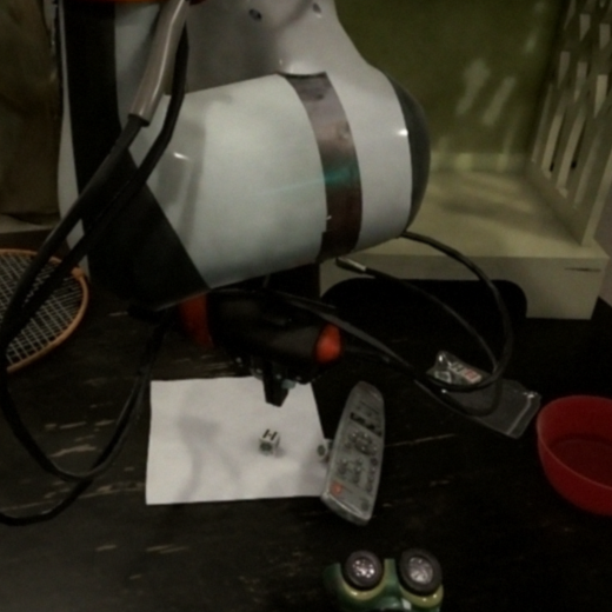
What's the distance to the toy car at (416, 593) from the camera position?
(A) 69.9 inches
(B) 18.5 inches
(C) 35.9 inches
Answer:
B
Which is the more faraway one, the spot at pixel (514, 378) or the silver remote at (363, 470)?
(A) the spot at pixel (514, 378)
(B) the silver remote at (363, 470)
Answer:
A
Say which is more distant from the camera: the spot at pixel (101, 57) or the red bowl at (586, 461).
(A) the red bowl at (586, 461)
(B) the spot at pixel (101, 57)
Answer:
A
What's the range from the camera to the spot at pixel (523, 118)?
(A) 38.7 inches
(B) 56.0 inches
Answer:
A
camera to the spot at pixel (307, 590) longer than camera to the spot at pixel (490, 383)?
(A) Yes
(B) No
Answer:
A
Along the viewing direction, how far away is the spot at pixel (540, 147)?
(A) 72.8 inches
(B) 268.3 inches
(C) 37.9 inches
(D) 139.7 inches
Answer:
C
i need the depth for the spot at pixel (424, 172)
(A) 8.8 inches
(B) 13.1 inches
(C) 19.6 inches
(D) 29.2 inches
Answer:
B
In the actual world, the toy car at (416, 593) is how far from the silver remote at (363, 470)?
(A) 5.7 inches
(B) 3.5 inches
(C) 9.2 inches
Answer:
A
